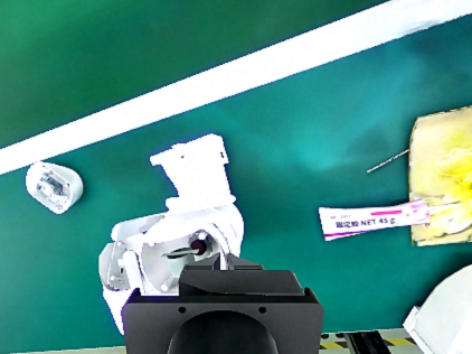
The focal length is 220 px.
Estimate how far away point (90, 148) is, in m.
0.378
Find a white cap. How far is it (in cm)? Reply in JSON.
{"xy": [68, 184], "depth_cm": 36.2}
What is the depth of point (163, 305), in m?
0.110
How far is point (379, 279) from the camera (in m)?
0.334
